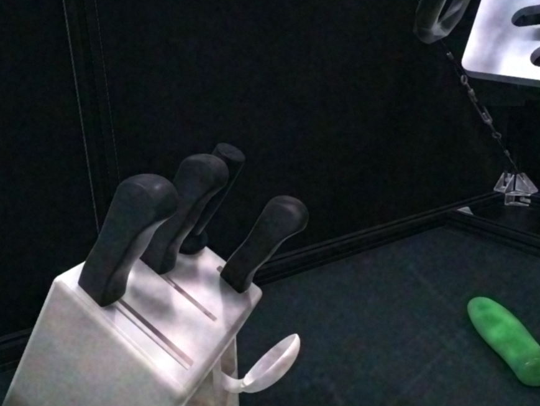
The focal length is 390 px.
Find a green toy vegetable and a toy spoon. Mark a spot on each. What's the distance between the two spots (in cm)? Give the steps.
Green toy vegetable: at (509, 335), depth ≈ 27.8 cm
Toy spoon: at (276, 368), depth ≈ 17.8 cm
Gap in the image plane ≈ 16.4 cm
Depth gap = 27.8 - 17.8 = 10.0 cm
Straight-line distance = √(gap in the image plane² + depth gap²) = √(16.4² + 10.0²) = 19.2 cm
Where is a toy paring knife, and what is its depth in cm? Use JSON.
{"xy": [277, 213], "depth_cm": 16.5}
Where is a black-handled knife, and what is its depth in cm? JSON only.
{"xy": [132, 234], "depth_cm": 12.6}
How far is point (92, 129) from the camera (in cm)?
29.3
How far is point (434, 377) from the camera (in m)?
0.27
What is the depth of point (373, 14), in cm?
44.8
